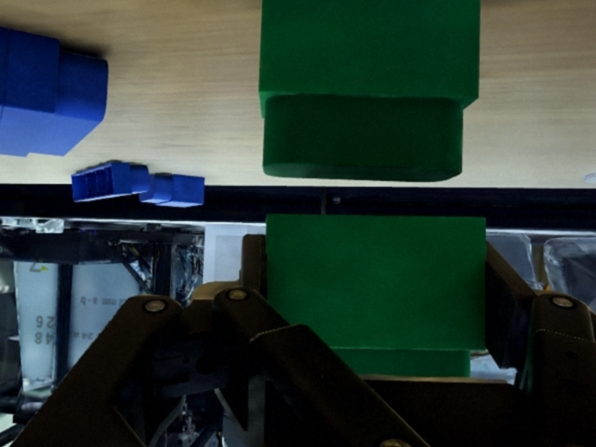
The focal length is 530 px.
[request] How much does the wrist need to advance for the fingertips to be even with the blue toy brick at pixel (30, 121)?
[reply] Approximately 0.068 metres
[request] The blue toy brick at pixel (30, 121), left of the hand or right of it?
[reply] Left
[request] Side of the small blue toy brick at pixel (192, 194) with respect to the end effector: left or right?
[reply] Left
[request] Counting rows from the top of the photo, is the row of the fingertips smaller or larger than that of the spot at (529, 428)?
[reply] Smaller
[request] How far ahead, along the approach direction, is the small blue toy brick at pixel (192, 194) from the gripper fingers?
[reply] Approximately 0.411 metres
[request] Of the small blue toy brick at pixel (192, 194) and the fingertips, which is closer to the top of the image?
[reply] The small blue toy brick at pixel (192, 194)
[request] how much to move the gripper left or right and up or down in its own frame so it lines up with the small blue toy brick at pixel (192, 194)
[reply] 0.122 metres left / 0.113 metres down
